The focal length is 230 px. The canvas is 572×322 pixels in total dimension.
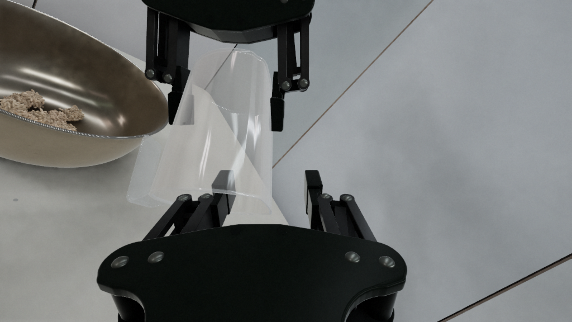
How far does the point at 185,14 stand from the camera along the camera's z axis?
120 millimetres

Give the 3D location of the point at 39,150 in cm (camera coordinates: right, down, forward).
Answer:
(-22.2, -0.9, 20.8)

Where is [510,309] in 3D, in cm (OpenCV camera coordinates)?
(30.5, 20.2, 31.5)

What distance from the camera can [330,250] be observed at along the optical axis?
0.241ft

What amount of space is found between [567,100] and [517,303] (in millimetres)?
282

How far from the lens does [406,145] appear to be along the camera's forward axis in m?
0.413

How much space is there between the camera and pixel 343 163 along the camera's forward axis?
472 millimetres

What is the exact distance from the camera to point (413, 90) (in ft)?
1.378

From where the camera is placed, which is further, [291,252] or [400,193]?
[400,193]

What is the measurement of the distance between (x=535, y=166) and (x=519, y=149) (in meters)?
0.029

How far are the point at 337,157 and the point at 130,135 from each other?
1.202 ft

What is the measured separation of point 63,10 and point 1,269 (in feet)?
1.721

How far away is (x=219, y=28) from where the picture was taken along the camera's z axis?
0.398 ft

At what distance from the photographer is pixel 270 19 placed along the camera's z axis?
12.0 cm

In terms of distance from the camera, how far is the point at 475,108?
366 millimetres

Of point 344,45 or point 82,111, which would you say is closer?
point 82,111

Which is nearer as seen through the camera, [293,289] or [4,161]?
[293,289]
